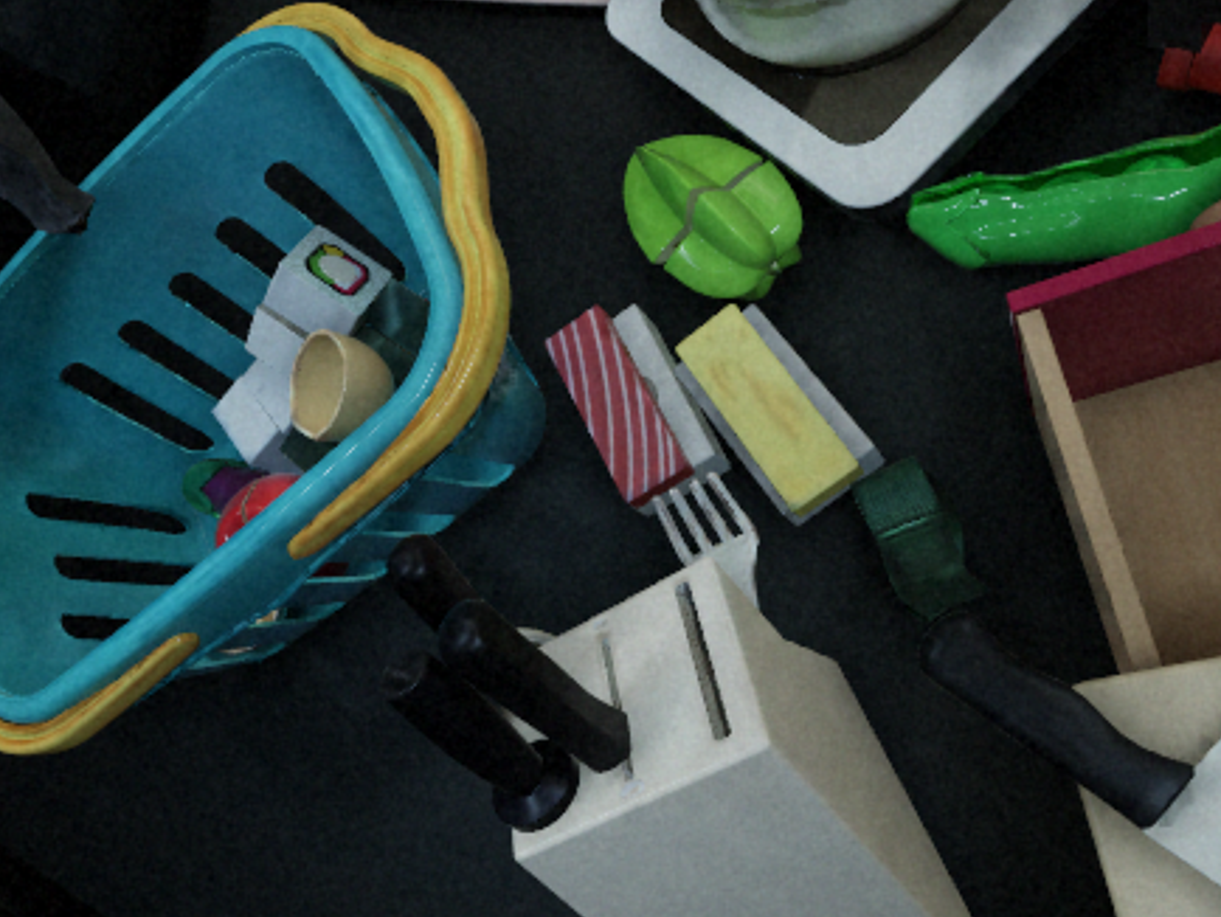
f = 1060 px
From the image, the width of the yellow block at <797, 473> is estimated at 2.5 cm.
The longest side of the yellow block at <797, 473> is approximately 7.7 cm.
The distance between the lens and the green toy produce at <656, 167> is 38.6 cm.
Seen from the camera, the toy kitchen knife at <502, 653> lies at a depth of 23.1 cm.
